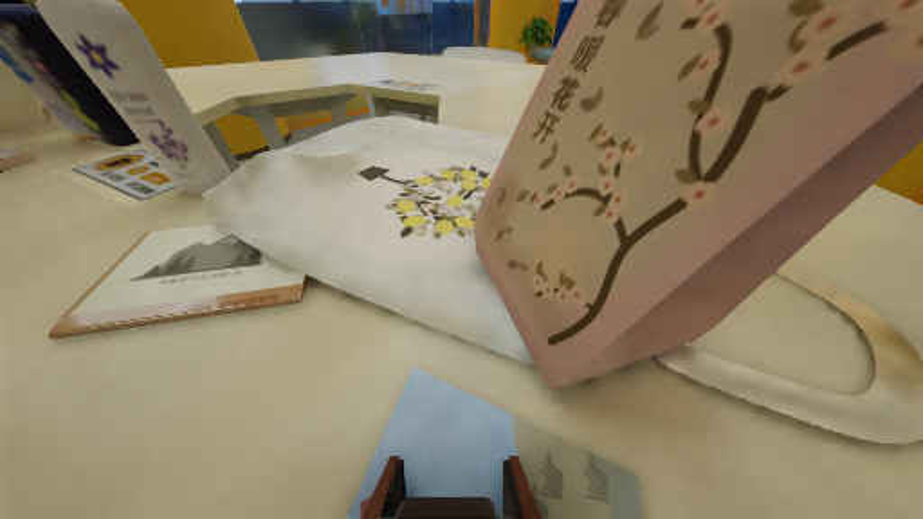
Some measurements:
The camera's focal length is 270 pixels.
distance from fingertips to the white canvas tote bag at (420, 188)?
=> 30.0 cm
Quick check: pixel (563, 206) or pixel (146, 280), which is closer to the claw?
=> pixel (563, 206)
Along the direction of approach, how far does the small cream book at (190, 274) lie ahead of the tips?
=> 10.8 cm
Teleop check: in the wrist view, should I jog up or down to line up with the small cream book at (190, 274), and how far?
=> up by 9.2 cm
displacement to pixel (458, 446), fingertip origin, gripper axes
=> right by 0.2 cm / up by 0.3 cm / forward by 2.2 cm
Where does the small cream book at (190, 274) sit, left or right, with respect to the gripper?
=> left
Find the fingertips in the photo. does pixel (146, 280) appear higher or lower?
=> higher
